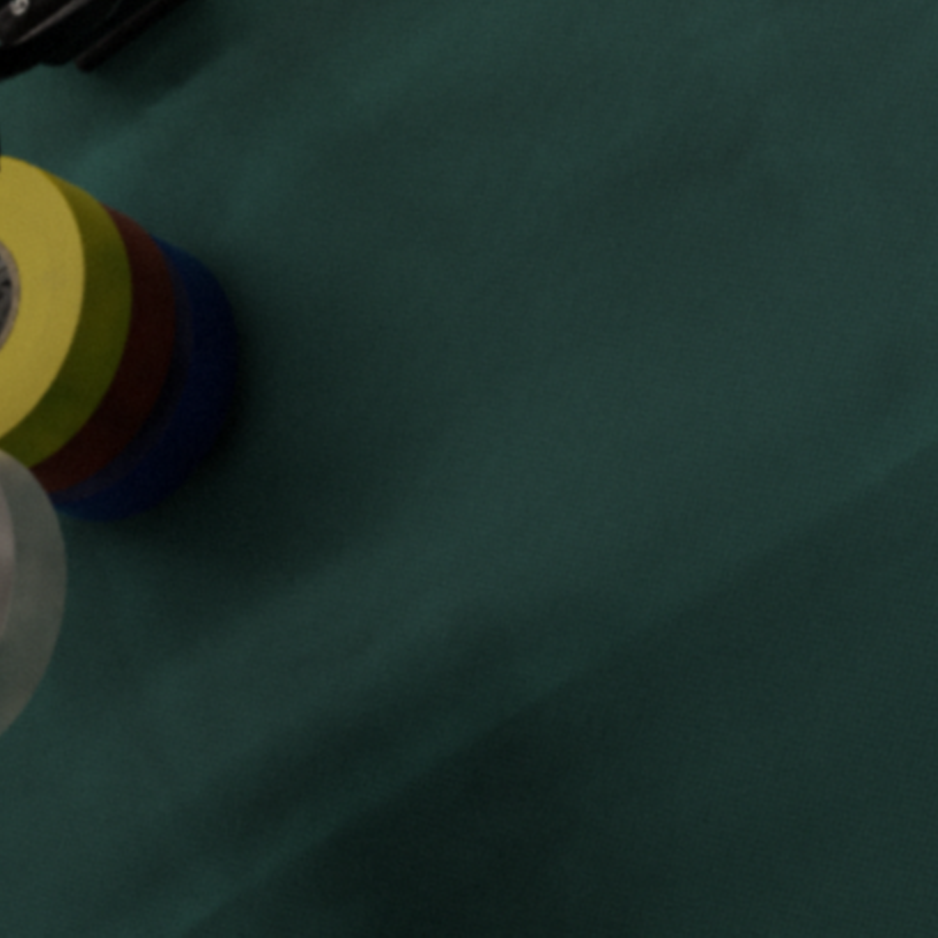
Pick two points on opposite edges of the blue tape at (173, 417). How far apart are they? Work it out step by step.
Real span ≈ 6.7 cm
Edges: (111, 521), (208, 269)
Span in the image = √((208 − 111)² + (521 − 269)²) = 270 px
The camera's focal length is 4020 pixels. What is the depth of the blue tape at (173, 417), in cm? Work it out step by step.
Depth = focal length × real span ÷ span in the image = 4020 × 6.7 ÷ 270 = 99.8 cm
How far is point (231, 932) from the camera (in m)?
0.947
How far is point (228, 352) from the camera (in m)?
0.990
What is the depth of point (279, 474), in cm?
97.8
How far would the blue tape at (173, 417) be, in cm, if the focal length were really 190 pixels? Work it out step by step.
Depth = focal length × real span ÷ span in the image = 190 × 6.7 ÷ 270 = 4.7 cm
